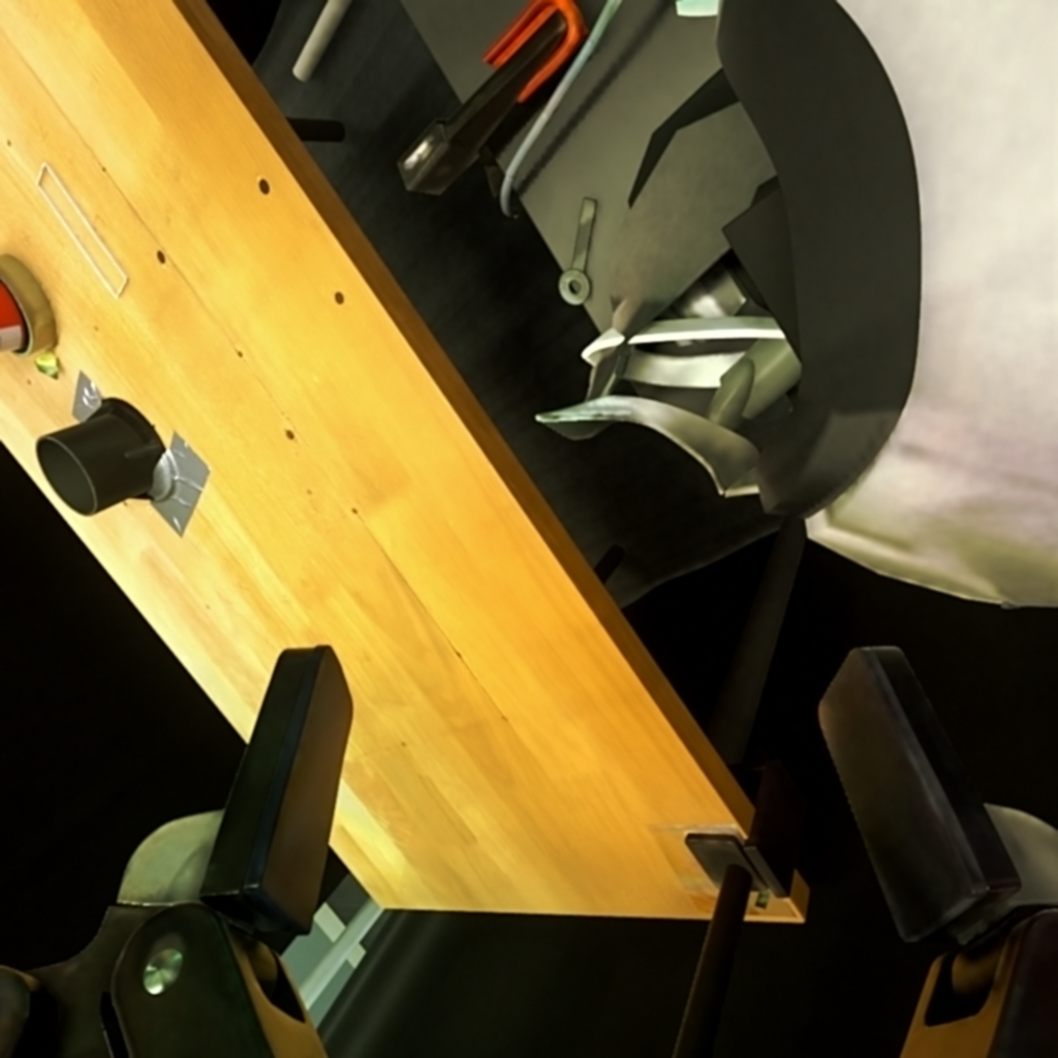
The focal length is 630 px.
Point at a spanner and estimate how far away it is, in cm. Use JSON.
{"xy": [585, 225], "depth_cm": 33.6}
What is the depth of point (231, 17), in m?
1.017
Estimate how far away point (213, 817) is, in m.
0.084
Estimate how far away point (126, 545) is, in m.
0.719
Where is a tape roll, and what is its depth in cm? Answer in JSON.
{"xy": [36, 317], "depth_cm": 56.4}
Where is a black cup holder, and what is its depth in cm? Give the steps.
Pixel: (115, 448)
Edges: (55, 493), (157, 432)
Size in pixels = √((157 − 55)² + (493 − 432)²) = 119 px
Real size ≈ 11.5 cm
Distance = focal length × real size ÷ size in pixels = 630 × 11.5 ÷ 119 = 60.9 cm
